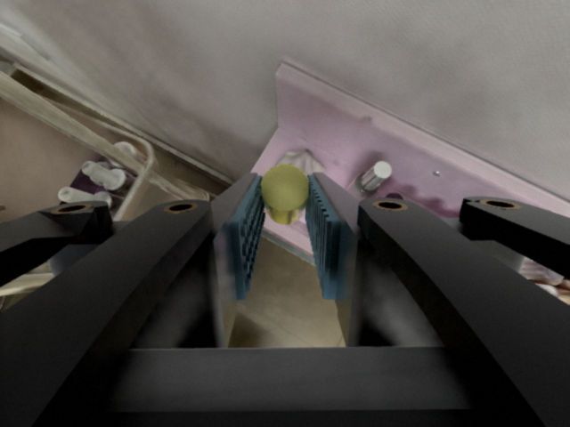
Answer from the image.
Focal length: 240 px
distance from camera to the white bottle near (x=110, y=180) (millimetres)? Roughly 325 mm.
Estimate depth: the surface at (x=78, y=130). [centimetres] Roughly 23.9 cm.
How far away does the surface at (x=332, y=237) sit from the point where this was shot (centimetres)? Roughly 5.6 cm.
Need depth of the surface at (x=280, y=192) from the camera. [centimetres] Roughly 9.8 cm.
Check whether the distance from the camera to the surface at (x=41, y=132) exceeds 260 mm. Yes.
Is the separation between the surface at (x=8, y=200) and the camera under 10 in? No.
